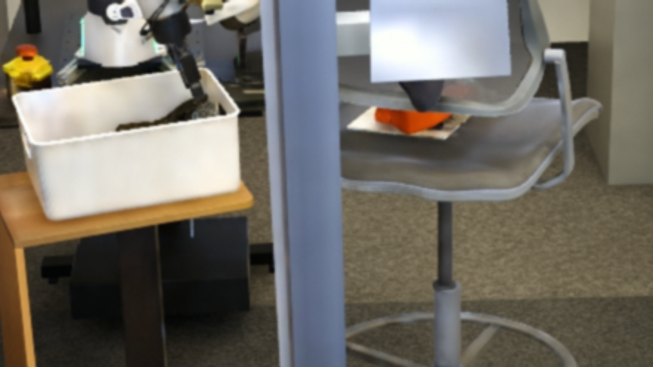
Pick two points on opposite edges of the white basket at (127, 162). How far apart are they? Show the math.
Real size: about 39.0 cm
Edge pixels: (25, 158), (237, 125)
Apparent size = sqrt((237 - 25)^2 + (158 - 125)^2) = 215 px
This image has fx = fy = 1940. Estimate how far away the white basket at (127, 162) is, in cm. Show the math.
Distance = focal length * real size / apparent size = 1940 * 39.0 / 215 = 351.9 cm
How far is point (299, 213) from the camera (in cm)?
290.2
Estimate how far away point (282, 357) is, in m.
3.031
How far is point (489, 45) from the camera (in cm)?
278.2
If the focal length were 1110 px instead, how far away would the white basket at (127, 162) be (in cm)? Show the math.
Distance = focal length * real size / apparent size = 1110 * 39.0 / 215 = 201.3 cm
